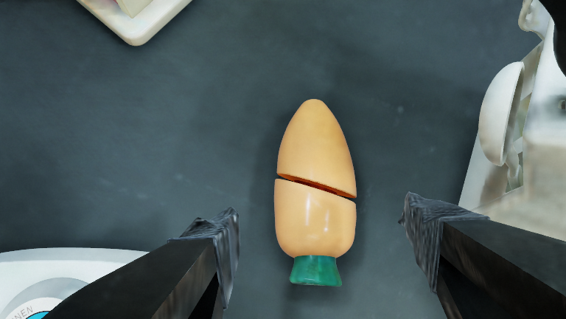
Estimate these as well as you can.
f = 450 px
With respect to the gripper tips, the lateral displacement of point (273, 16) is 1.5 centimetres left.
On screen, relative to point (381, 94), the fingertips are lower.
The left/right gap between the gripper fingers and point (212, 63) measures 4.6 centimetres left.
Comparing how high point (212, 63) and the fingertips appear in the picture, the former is higher.
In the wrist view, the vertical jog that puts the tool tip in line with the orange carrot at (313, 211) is 2.0 centimetres down.
